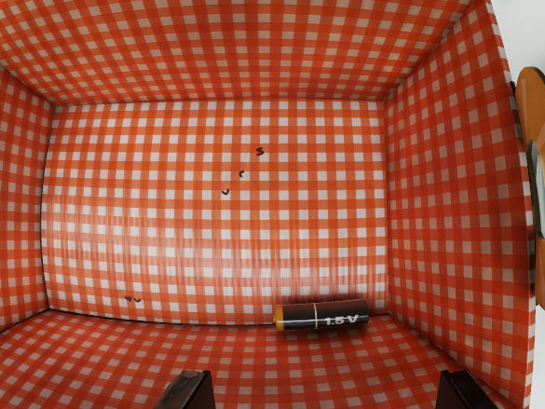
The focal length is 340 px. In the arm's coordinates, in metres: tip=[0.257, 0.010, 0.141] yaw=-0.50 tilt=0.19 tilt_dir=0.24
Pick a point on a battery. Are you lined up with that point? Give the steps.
Battery: pixel (320, 314)
Where the gripper would land: (300, 319)
Error right in the image ~ 0.010 m
Error up in the image ~ 0.003 m
Image right, in the arm's axes = (cos(yaw), sin(yaw)) = (cos(-0.50), sin(-0.50)) = (0.878, -0.479)
Image up, in the arm's axes = (-sin(yaw), cos(yaw)) = (0.479, 0.878)
Move = error right * image right + error up * image up = 0.010 * (0.878, -0.479) + 0.003 * (0.479, 0.878) = (0.010, -0.002) m
New position = tip + move = (0.257, 0.010) + (0.010, -0.002) = (0.267, 0.008) m
Length of the move = sqrt(0.010**2 + (-0.002)**2) = 0.010 m
Lined up (within 0.02 m)? 0.010 < 0.02, so yes
